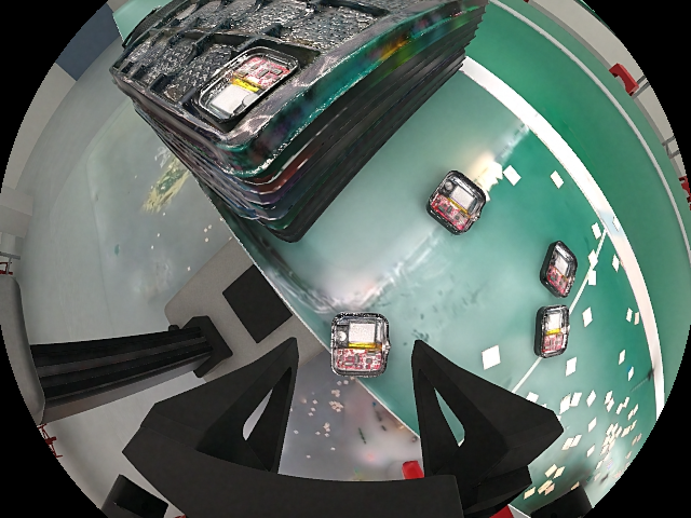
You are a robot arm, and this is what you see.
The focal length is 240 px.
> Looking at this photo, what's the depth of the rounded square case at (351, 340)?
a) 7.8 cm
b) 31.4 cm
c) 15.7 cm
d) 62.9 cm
c)
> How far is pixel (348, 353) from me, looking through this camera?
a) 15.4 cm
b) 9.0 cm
a)
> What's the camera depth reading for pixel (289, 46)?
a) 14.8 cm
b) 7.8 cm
b)
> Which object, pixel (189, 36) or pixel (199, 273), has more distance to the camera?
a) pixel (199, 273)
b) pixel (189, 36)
a)
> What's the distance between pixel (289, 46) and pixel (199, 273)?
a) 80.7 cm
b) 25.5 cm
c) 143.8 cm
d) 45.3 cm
a)
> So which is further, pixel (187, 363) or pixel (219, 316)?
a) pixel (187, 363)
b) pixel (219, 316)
b)
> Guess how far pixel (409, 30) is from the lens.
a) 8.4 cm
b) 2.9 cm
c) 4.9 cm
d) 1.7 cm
a)
